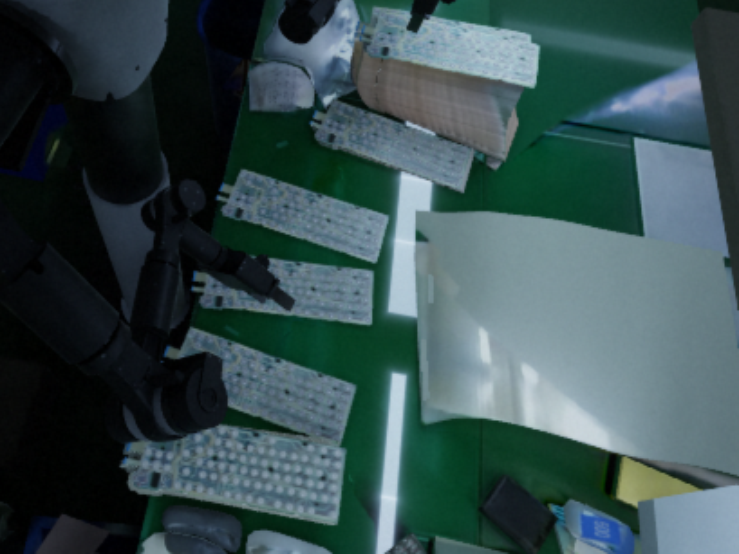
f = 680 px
The object referred to as the white keypad membrane sheet at (266, 199) is roughly 1.2 feet long.
